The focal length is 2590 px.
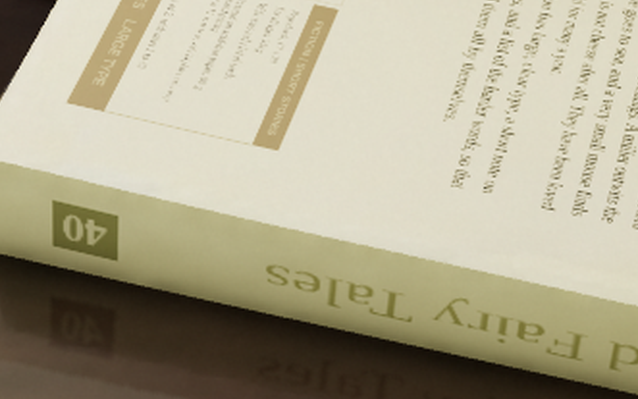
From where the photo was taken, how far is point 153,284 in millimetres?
455

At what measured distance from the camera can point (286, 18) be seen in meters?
0.487

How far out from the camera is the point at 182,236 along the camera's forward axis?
0.446 meters

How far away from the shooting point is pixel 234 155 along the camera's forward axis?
0.454m

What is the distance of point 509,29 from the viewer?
490 millimetres

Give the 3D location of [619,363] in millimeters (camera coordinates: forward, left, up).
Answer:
(440, -50, -27)

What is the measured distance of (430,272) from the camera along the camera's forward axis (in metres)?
0.437

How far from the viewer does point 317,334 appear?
45.1 cm

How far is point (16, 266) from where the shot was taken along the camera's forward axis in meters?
0.459

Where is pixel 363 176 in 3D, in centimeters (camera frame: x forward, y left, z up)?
(45.2, -0.8, 0.4)

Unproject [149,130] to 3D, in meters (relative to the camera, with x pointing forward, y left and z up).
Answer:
(0.457, 0.030, 0.012)

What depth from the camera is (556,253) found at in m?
0.440

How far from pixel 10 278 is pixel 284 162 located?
0.053 metres
